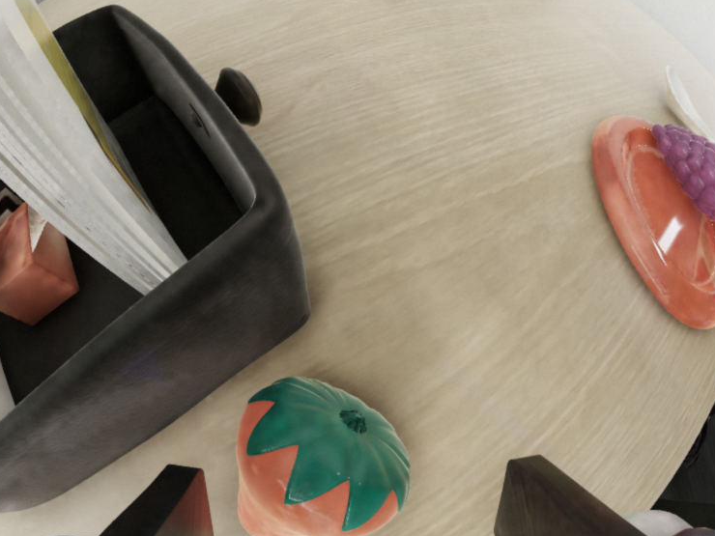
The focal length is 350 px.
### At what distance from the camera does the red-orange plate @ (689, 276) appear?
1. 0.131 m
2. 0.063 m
1.

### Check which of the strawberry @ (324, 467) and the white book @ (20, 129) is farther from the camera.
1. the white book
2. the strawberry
2.

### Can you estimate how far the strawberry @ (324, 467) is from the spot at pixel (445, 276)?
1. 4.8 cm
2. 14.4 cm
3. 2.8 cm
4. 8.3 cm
4.

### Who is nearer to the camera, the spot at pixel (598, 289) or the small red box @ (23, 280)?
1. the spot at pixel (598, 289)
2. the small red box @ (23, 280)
2.

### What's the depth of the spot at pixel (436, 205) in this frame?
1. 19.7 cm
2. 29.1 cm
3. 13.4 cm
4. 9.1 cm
3.

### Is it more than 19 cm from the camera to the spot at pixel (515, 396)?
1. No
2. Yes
1.

